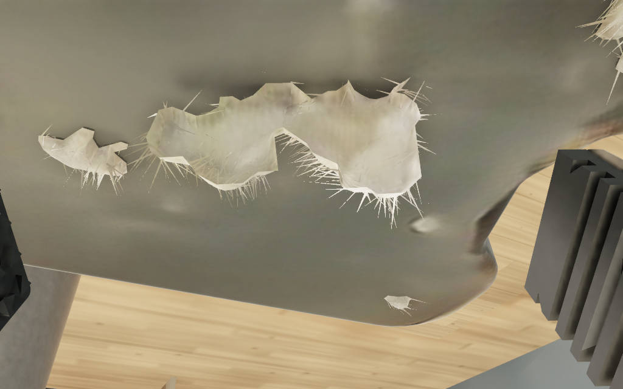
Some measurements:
In the wrist view, how should the gripper be shifted to sit in line with the spot at (609,5)? Use mm. Return JSON. Positive means right and down.
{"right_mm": 68, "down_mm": -28}
Would lining up on the spot at (47,317) mean heading right? Return JSON.
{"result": false}
Which side of the fingers is the spot at (249,149) on, and how far over? Use mm. Return JSON. Use signs: + is right.
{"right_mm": -10}
End effector frame, image vertical: up or down toward the spot at (47,317)? Return JSON.
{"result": "down"}
would 300 mm of forward travel leave the gripper short of the spot at (47,317)
Return JSON.
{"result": false}
